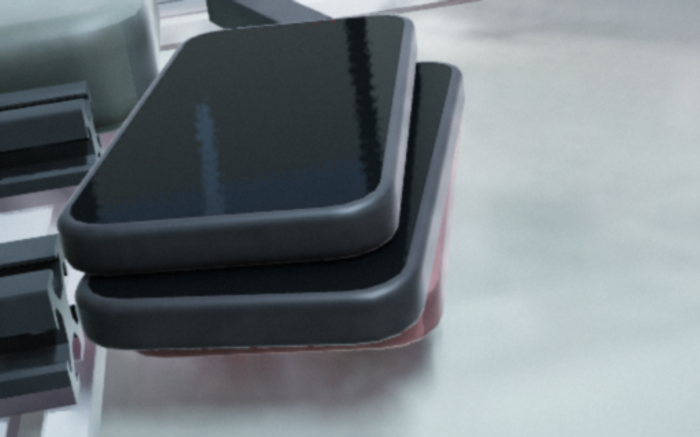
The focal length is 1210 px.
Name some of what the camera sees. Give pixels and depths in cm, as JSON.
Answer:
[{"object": "phone", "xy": [187, 298], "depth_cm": 24.6}]

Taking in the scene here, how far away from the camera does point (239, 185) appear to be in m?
0.266

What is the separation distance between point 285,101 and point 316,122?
2.0 centimetres

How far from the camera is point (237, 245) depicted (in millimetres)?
252

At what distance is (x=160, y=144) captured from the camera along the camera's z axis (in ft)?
0.974

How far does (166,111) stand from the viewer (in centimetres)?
31.9

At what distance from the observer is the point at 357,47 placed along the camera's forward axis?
35.1 cm

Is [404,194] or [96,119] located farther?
[96,119]

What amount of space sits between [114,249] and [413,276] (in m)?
0.064

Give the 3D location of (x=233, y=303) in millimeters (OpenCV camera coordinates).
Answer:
(-24, 17, 243)

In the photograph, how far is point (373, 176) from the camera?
0.261 metres

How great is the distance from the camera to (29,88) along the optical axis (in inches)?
15.64

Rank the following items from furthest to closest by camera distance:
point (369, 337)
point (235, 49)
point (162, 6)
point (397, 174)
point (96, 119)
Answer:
point (162, 6) → point (96, 119) → point (235, 49) → point (397, 174) → point (369, 337)

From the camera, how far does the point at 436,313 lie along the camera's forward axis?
265mm

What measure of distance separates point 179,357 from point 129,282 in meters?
0.024

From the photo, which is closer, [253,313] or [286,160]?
[253,313]

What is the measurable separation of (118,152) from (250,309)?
7.3cm

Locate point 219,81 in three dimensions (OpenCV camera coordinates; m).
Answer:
(-0.037, -0.038, 0.338)
